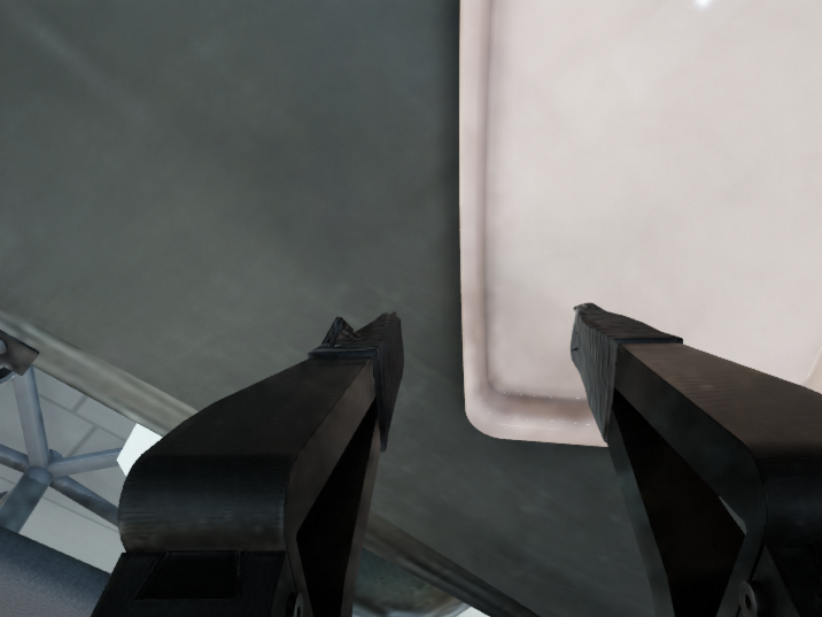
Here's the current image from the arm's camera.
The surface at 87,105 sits 14.5 centimetres from the gripper's fingertips.
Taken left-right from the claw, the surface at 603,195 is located 4.3 centimetres to the right.
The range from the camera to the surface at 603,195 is 21.1 centimetres.
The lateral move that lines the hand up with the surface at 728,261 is 9.0 centimetres to the right.
